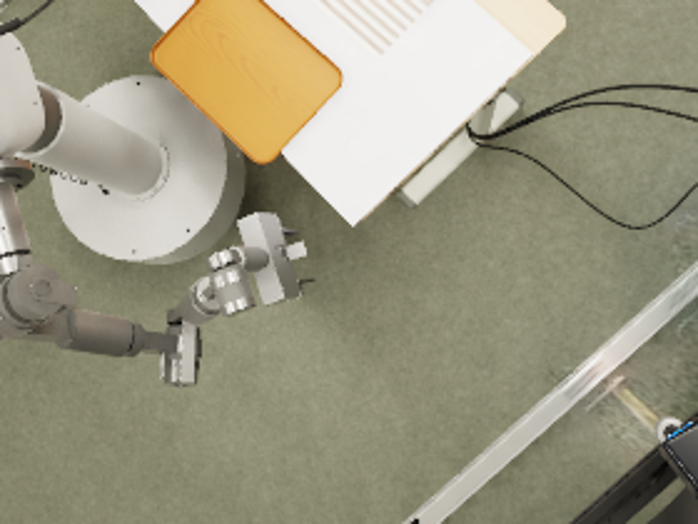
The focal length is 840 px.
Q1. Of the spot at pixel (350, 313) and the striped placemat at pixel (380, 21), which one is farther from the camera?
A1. spot at pixel (350, 313)

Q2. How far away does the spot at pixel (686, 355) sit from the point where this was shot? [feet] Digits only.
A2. 7.5

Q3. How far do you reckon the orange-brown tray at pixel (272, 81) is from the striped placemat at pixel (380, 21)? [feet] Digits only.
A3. 0.8

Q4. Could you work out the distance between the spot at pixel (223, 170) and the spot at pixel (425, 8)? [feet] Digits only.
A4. 2.4

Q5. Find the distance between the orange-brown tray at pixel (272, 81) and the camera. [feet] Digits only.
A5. 5.7

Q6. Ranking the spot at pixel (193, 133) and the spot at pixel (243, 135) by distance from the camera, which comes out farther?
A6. spot at pixel (193, 133)

